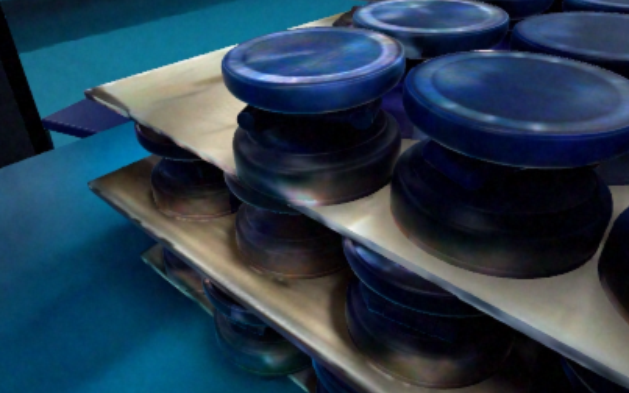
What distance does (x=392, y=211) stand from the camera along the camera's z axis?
157 mm

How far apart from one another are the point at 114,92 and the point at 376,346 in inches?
7.56

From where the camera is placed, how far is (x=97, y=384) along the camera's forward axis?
0.703ft

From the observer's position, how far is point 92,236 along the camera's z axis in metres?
0.306

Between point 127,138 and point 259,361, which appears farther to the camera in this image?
point 127,138

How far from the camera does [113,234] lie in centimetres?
30.7

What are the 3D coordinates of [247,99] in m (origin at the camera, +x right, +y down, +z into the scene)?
(-0.021, -0.030, 0.151)

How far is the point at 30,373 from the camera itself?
21.9cm

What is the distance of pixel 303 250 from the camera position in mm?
194

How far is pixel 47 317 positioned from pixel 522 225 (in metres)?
0.232

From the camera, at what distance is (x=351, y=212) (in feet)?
0.528

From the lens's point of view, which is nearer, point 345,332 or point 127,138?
point 345,332

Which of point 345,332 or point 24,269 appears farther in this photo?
point 24,269

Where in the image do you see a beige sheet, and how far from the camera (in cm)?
(597,339), 11.7 cm

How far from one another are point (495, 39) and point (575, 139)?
0.090 meters

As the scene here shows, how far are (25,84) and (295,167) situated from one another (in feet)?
1.607

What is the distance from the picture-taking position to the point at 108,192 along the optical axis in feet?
0.844

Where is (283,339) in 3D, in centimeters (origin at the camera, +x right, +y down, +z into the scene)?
(-1.4, 6.1, 21.1)
